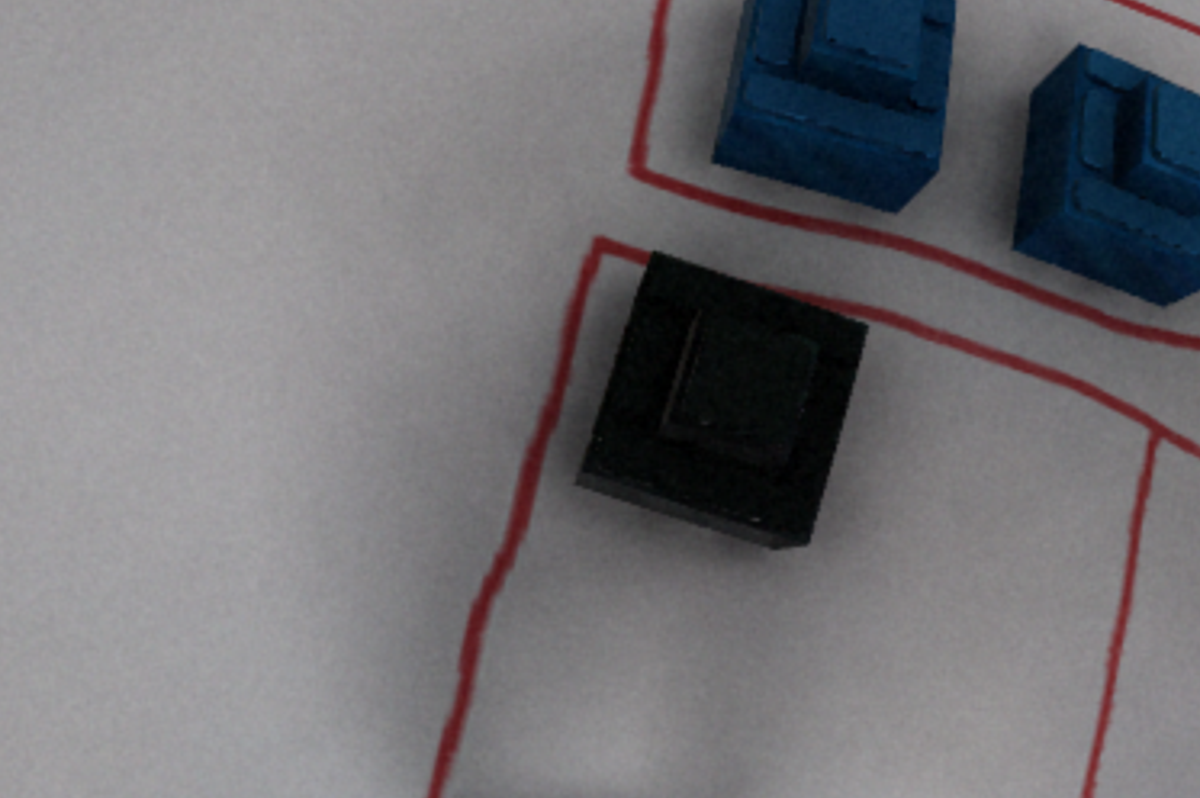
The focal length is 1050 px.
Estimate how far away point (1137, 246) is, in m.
0.143
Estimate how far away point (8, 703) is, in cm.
14.9
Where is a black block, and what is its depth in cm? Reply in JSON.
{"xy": [751, 390], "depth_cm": 12.6}
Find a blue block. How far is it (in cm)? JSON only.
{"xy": [1101, 204], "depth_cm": 14.1}
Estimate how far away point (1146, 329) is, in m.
0.161
